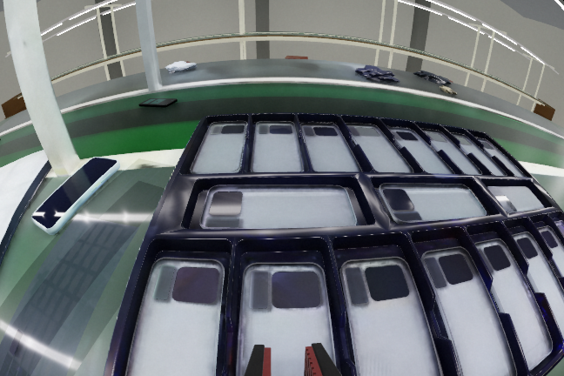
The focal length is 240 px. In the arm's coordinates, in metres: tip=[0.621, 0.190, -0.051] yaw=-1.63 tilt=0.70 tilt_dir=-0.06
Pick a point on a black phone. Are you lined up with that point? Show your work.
Black phone: at (72, 199)
Going straight down, the gripper lands at: (285, 374)
Offset right in the picture ≈ -0.282 m
Offset up in the picture ≈ 0.174 m
Picture right, in the arm's axes = (cos(yaw), sin(yaw)) = (cos(-1.63), sin(-1.63)) = (-0.059, -0.998)
Picture up, in the arm's axes = (-sin(yaw), cos(yaw)) = (0.998, -0.059)
Move = offset right · picture right + offset up · picture up = -0.282 · (-0.059, -0.998) + 0.174 · (0.998, -0.059) = (0.190, 0.271) m
Goal = tip + move = (0.621, 0.190) + (0.190, 0.271) = (0.811, 0.461) m
Length of the move = √(0.190² + 0.271²) = 0.331 m
Lined up (within 0.02 m)? 0.331 ≥ 0.02, so no
